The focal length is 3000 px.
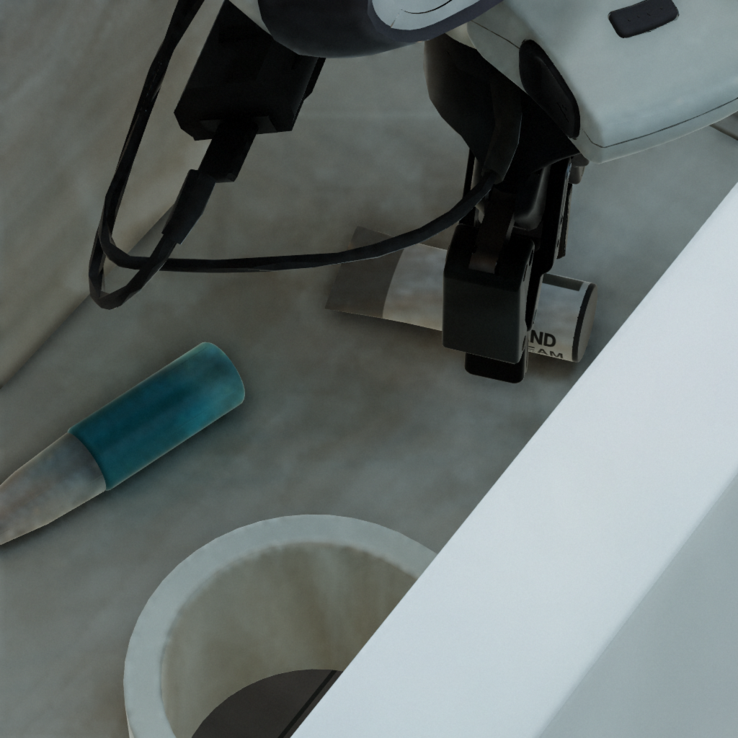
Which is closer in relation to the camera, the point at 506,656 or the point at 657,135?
the point at 506,656

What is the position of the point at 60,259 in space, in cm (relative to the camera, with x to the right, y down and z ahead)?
(-11.4, -4.0, 110.4)

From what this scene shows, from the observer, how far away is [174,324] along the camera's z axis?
1.130 m

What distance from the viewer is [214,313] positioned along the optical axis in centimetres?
113.3

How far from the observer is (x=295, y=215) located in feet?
3.805

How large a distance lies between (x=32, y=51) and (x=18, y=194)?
6.3cm

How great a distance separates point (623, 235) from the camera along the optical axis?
1154mm

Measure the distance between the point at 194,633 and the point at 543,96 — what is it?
0.219 metres

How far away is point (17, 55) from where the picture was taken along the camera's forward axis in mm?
1002

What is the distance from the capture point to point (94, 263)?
3.201 ft

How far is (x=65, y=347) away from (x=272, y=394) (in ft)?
0.265

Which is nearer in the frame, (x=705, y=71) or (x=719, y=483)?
(x=719, y=483)

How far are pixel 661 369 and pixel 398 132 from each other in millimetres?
400

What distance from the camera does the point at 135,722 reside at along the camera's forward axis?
95.7cm

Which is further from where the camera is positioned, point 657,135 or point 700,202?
point 700,202

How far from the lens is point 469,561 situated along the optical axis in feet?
2.513

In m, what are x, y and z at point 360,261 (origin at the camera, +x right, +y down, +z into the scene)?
(-0.003, -0.040, 1.126)
